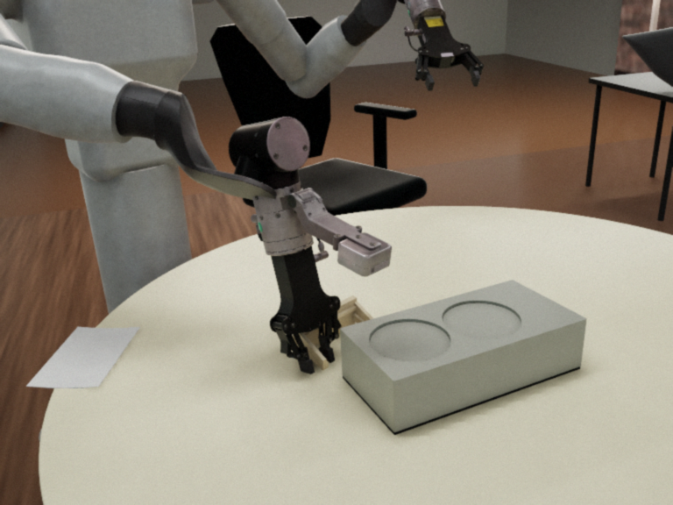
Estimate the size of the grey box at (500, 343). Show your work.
Actual span ≈ 27.6 cm
Opposite edges: (350, 386), (586, 319)
Apparent span = √((586 - 350)² + (386 - 319)²) = 245 px
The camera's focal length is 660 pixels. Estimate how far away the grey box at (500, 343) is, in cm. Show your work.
Distance = focal length · actual span / apparent span = 660 · 27.6 / 245 = 74.4 cm
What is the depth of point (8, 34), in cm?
78.8
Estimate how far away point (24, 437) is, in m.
1.892
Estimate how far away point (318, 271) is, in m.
1.050
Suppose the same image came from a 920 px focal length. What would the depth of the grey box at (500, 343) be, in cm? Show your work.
Distance = focal length · actual span / apparent span = 920 · 27.6 / 245 = 103.6 cm
